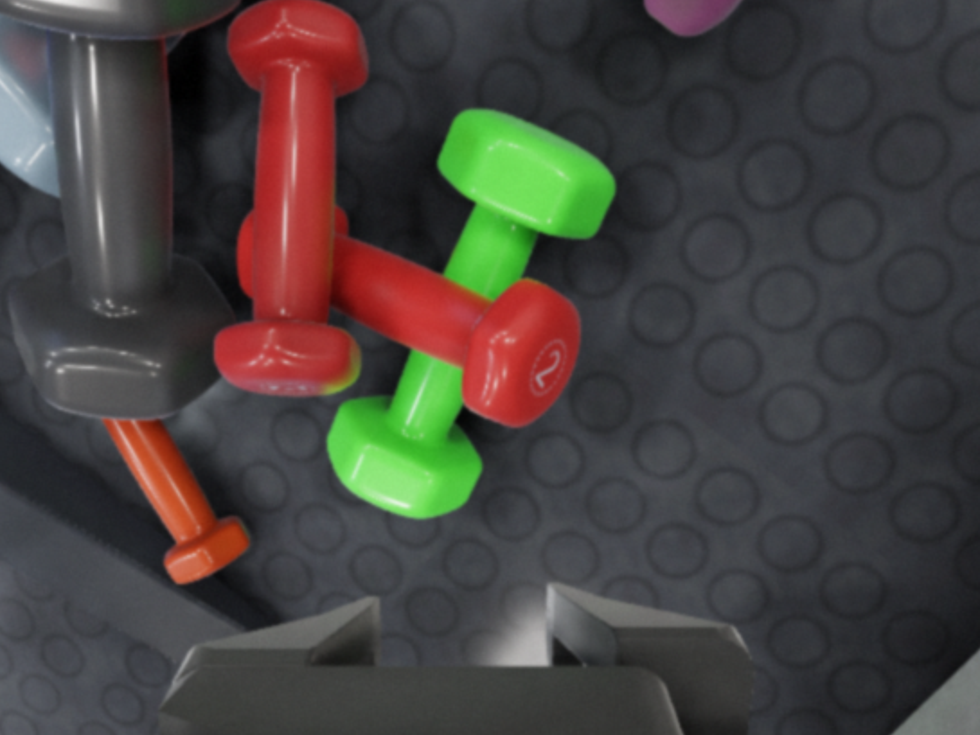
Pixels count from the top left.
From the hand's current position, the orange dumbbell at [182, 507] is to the left.
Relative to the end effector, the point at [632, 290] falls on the right.
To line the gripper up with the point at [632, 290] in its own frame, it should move 0.070 m to the right and 0.041 m up.
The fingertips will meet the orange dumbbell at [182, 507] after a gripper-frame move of 0.132 m to the left, 0.065 m down and 0.226 m forward.
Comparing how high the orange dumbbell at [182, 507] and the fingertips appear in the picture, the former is higher.
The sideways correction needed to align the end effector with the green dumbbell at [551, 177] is 0.030 m to the right.
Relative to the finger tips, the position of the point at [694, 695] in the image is lower.
